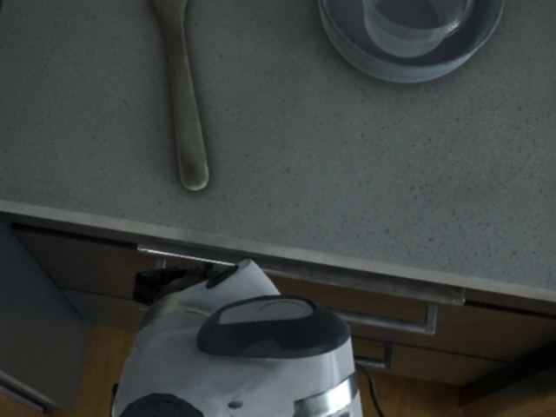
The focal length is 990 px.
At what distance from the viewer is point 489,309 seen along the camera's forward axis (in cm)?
111.8

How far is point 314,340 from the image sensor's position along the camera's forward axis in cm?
69.4

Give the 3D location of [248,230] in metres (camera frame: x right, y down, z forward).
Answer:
(-0.027, 0.020, 0.909)

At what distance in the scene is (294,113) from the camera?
37.21 inches

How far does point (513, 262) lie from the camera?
91.3 cm

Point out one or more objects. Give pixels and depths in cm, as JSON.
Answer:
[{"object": "long utensil", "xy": [187, 141], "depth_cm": 91.7}]

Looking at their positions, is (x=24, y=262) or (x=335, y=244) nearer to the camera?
(x=335, y=244)

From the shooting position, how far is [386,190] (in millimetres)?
927

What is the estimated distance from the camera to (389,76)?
3.019ft

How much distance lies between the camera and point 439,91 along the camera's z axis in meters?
0.96

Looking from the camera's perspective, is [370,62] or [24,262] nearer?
[370,62]

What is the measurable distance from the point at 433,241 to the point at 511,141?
0.422ft

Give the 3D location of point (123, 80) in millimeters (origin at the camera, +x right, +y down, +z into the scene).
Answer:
(-148, -123, 946)

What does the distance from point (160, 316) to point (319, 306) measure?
13.4 centimetres

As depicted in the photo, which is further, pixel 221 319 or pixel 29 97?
pixel 29 97

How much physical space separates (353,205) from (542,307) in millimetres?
295

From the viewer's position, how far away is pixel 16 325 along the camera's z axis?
123.3cm

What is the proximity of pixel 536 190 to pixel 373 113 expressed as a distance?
0.562ft
